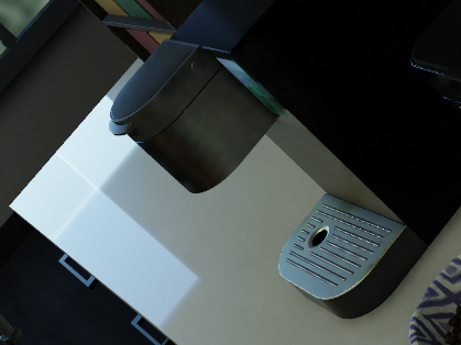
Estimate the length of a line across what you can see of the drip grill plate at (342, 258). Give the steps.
True size ≈ 11.9 cm
Opposite edges: (302, 289), (366, 208)
Apparent size = √((366 − 302)² + (289 − 208)²) = 103 px
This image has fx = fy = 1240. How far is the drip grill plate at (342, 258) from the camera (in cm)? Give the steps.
Distance from the camera = focal length × true size ÷ apparent size = 1240 × 11.9 ÷ 103 = 143.3 cm
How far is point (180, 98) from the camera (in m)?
1.352
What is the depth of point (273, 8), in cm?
129.5
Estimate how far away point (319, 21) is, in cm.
131.4
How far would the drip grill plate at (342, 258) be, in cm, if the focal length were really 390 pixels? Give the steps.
Distance from the camera = focal length × true size ÷ apparent size = 390 × 11.9 ÷ 103 = 45.1 cm
